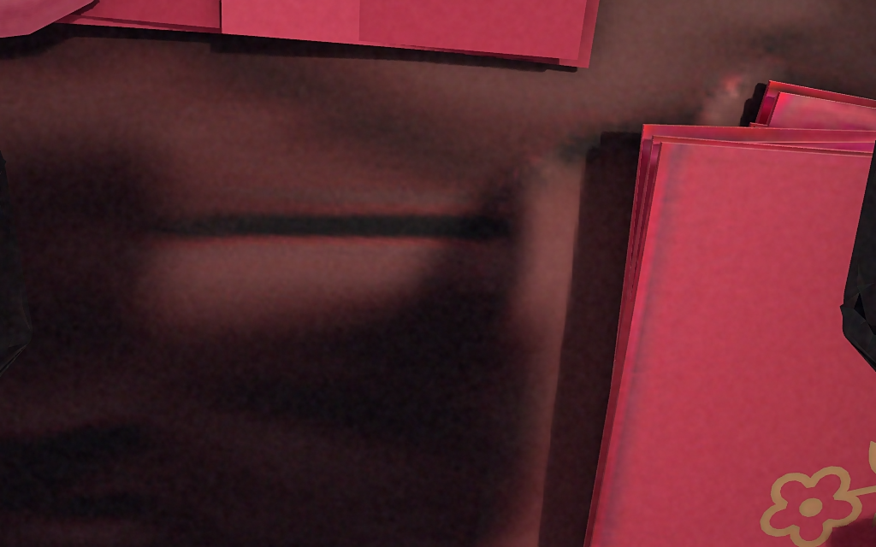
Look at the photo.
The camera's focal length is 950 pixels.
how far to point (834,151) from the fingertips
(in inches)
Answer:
Around 4.0 in
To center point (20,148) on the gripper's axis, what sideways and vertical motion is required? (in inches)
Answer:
Left 3.3 in, down 0.7 in
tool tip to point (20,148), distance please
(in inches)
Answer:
Around 5.1 in
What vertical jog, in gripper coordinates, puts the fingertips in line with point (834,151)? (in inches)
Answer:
Down 0.5 in
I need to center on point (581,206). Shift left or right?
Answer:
Right
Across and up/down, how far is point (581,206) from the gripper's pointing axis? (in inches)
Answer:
Right 1.2 in, down 1.2 in
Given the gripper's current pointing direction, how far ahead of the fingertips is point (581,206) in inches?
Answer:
Around 3.8 in
